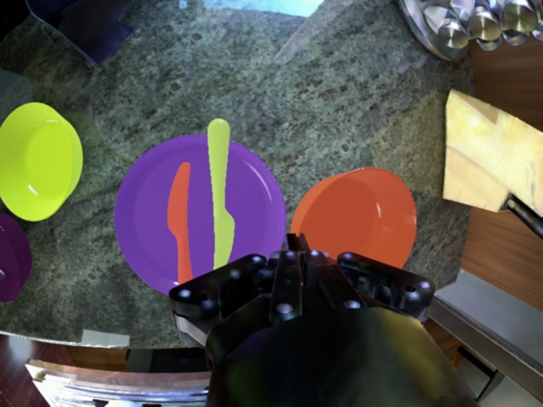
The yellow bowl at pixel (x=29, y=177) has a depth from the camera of twenty-one centimetres.
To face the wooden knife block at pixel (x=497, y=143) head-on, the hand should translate twenty-eight centimetres right and ten centimetres up.
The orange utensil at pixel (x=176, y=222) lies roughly fourteen centimetres from the fingertips.
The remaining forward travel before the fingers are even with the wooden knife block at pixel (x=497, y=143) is eight centimetres.
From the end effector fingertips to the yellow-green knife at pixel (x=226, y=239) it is eleven centimetres.
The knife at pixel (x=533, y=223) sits thirty-one centimetres from the gripper's fingertips.
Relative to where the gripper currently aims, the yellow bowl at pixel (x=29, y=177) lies thirty-one centimetres left and six centimetres up.
